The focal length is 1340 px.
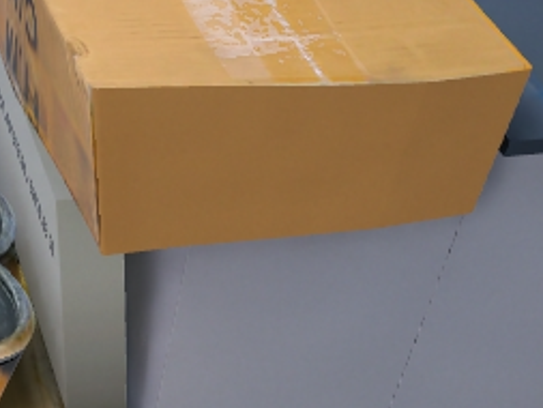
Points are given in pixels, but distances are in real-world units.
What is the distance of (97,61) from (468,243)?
301 mm

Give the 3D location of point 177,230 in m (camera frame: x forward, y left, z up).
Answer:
(0.720, 0.051, -0.014)

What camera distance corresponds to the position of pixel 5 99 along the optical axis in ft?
2.867

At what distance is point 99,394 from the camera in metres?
0.866

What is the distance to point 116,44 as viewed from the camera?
0.675 m

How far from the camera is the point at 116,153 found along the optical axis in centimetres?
66.6

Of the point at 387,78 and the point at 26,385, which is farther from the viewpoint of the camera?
the point at 26,385

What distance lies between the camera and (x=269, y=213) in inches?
28.89

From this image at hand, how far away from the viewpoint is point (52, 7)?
2.283 feet

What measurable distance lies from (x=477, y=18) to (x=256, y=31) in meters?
0.134

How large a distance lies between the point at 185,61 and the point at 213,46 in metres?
0.025

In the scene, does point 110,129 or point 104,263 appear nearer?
point 110,129

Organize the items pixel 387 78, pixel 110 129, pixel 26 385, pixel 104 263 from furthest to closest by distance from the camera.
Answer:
1. pixel 26 385
2. pixel 104 263
3. pixel 387 78
4. pixel 110 129

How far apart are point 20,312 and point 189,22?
23.5 cm

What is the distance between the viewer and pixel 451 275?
34.13 inches

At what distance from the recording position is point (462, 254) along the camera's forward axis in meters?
0.855

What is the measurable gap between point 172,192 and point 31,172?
0.526 ft

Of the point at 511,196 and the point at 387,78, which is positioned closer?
the point at 387,78

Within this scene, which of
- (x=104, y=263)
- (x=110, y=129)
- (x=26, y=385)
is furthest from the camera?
(x=26, y=385)

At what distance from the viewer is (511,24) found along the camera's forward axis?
86.4cm

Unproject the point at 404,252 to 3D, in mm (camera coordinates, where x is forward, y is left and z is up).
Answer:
(837, -83, -30)

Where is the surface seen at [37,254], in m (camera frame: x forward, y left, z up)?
(0.865, 0.153, -0.033)

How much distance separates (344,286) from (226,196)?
15.5 cm
